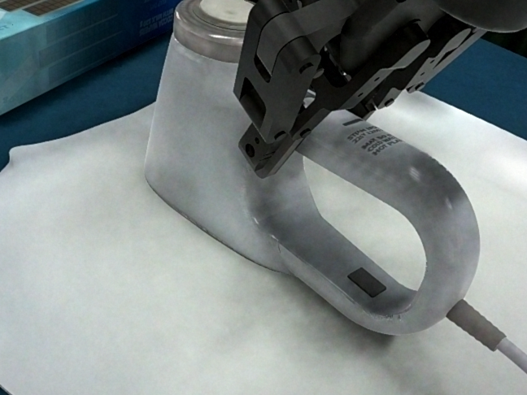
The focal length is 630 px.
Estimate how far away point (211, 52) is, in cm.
29.2
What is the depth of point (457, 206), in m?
0.248
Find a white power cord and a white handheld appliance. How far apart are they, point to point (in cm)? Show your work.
White power cord: at (524, 361), depth: about 25.4 cm
White handheld appliance: at (289, 225), depth: about 32.6 cm
Gap in the image plane: about 11.3 cm
Depth gap = 32.6 - 25.4 = 7.2 cm
Straight-line distance = sqrt(gap in the image plane^2 + depth gap^2) = sqrt(11.3^2 + 7.2^2) = 13.4 cm
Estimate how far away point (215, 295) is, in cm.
30.3
